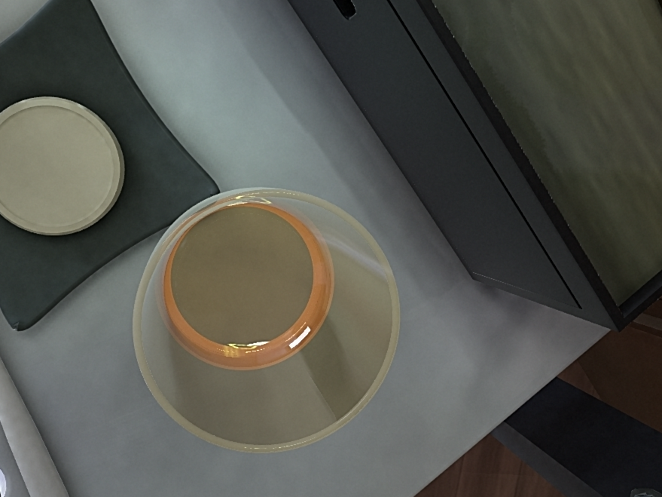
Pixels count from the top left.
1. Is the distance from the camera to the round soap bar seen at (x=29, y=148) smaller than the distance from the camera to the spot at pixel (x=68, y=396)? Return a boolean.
True
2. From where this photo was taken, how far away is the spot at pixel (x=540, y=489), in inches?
48.4
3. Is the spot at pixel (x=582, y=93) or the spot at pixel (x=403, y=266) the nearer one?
spot at pixel (x=582, y=93)
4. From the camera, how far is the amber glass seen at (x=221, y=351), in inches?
9.3
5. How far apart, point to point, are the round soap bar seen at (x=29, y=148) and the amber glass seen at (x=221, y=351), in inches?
3.7
